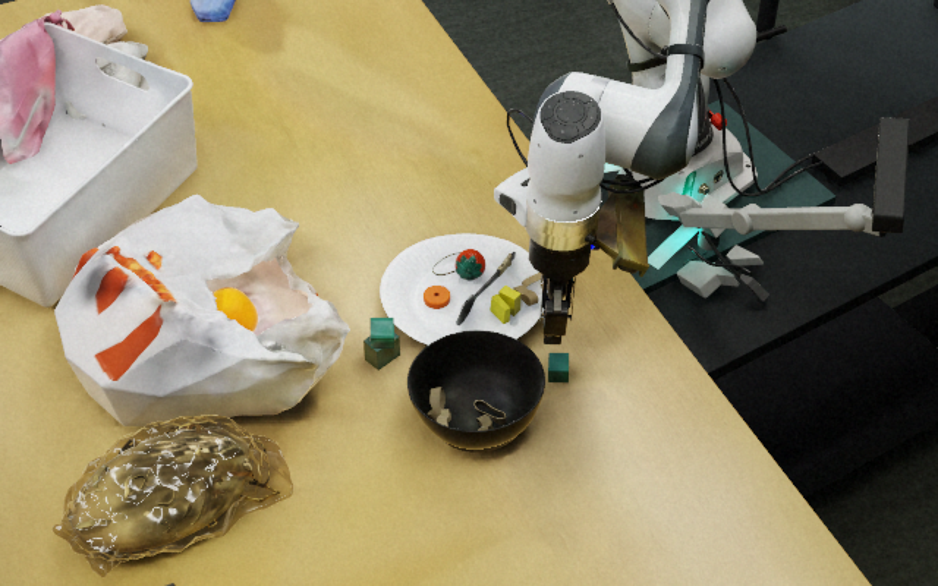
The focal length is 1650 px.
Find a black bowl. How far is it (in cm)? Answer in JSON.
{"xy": [496, 368], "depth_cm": 211.5}
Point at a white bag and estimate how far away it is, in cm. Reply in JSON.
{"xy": [119, 312], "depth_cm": 201.7}
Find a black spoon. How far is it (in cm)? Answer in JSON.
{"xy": [509, 260], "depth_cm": 224.7}
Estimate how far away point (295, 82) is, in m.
2.56
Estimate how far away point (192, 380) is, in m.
1.98
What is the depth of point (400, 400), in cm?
210.3
